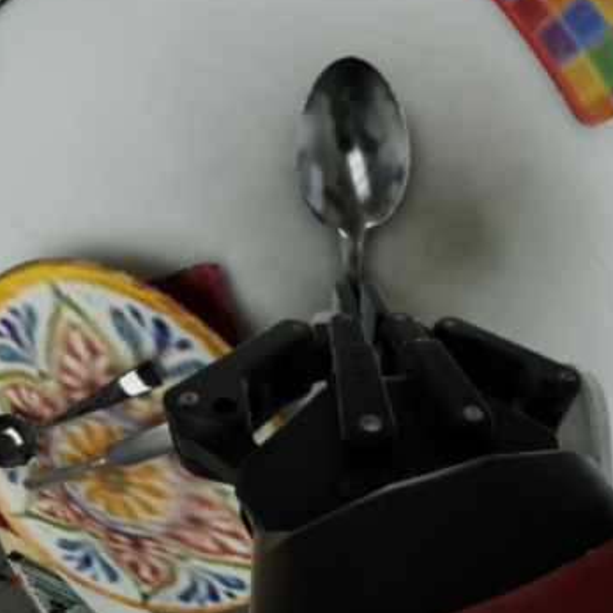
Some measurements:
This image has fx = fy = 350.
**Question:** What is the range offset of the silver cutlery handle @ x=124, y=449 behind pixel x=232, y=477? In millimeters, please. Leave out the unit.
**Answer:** 90

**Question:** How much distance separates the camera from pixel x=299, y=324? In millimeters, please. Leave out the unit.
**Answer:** 122

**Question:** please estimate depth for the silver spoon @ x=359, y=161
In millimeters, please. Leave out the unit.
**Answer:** 162

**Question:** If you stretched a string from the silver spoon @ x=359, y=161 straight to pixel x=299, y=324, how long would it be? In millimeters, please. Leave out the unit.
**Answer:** 91

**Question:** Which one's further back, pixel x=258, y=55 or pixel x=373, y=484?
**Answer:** pixel x=258, y=55

